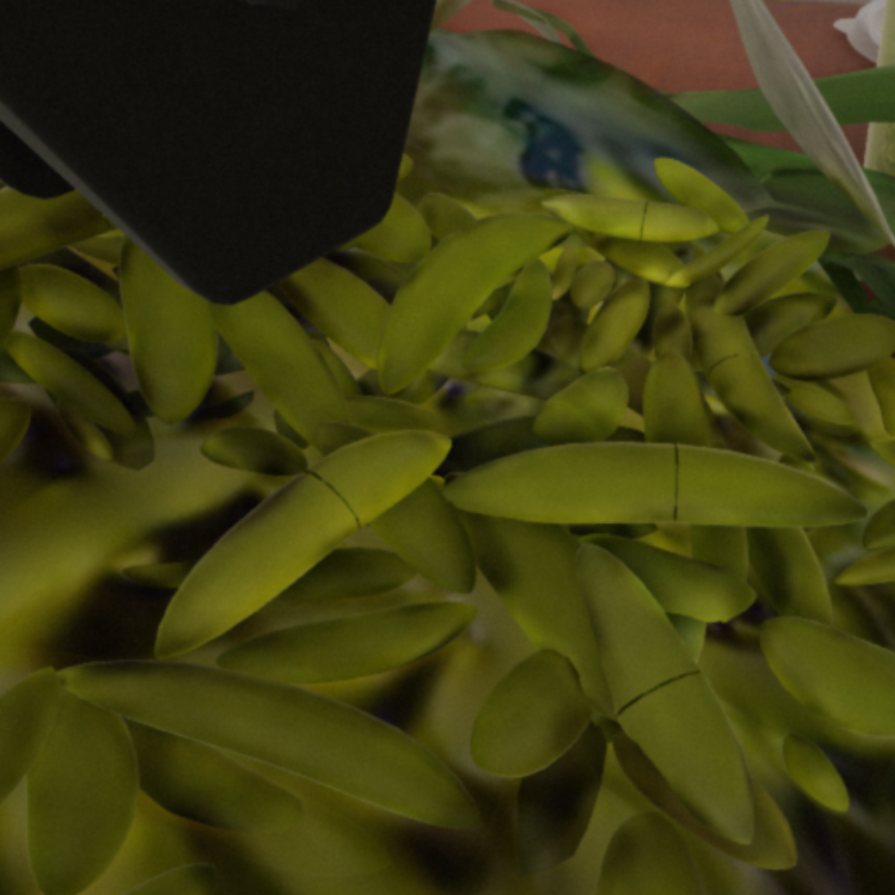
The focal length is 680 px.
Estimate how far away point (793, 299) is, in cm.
12.4
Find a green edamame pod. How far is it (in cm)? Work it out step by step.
Location: (529, 481)
Edges: (450, 482), (675, 482)
Size in the image = 675 - 450 = 225 px
Real size ≈ 2.8 cm
Depth = focal length × real size / size in the image = 680 × 2.8 / 225 = 8.5 cm
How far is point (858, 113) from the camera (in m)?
0.148
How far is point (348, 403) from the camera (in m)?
0.094
